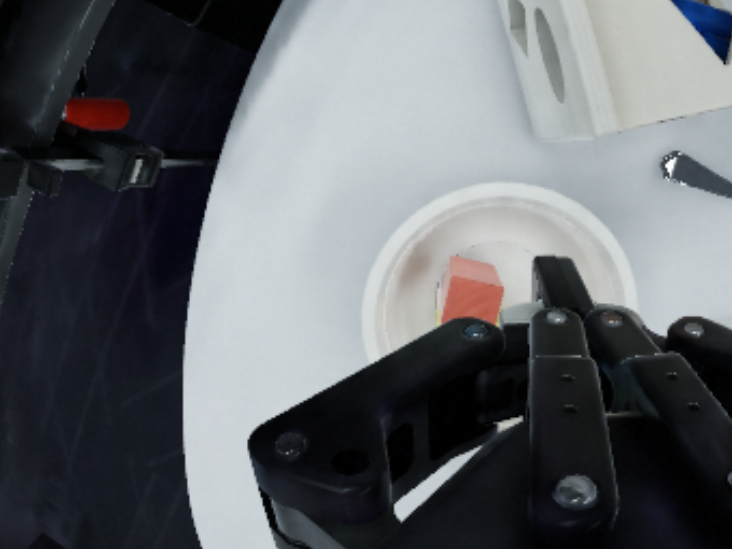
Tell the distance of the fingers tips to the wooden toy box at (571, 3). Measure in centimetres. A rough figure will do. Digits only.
11

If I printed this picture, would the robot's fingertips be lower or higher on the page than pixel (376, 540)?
higher

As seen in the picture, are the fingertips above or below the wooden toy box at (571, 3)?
below

